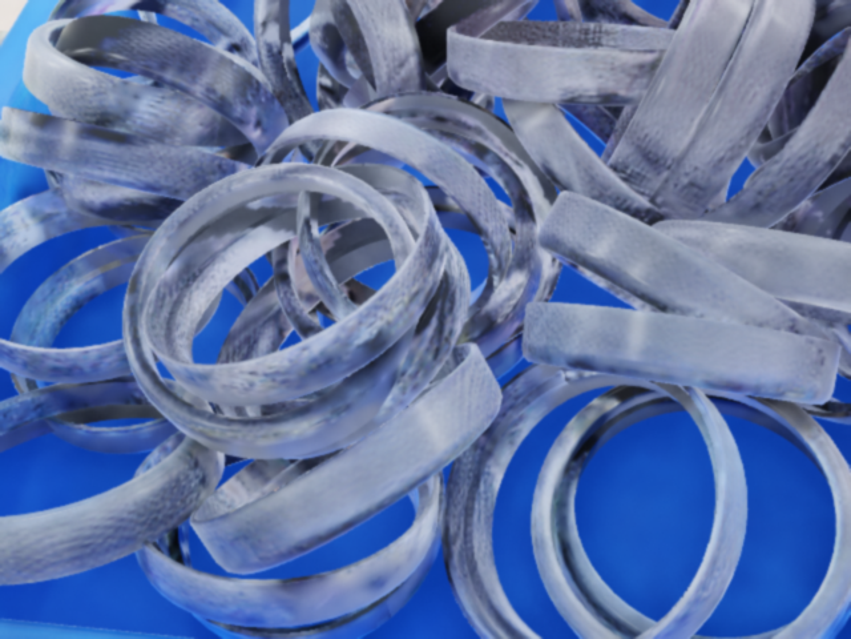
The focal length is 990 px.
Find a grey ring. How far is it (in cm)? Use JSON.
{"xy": [250, 513], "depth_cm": 15.2}
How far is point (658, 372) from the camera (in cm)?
16.5
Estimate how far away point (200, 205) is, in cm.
19.7
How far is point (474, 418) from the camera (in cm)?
16.0
